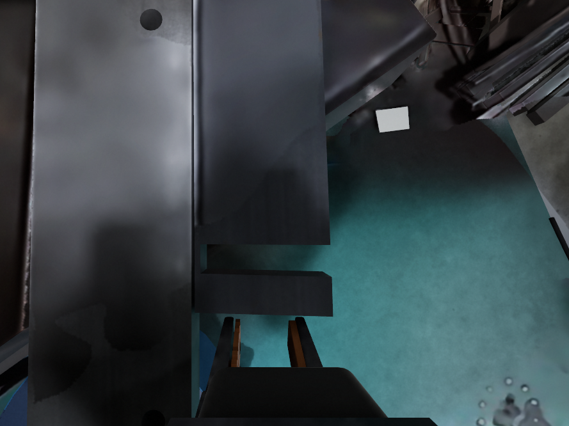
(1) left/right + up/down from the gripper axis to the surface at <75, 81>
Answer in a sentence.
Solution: In the gripper frame, pointing the fingers straight at the surface at <75, 81> calls for a shift of 0.080 m to the left and 0.107 m up.
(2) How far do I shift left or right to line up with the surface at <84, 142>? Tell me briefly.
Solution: About 0.075 m to the left.
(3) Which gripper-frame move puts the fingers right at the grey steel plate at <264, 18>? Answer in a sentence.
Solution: Move the gripper 0.000 m to the left, 0.133 m up and 0.034 m forward.
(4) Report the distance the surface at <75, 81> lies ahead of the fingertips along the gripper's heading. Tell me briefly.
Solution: Something like 0.024 m.
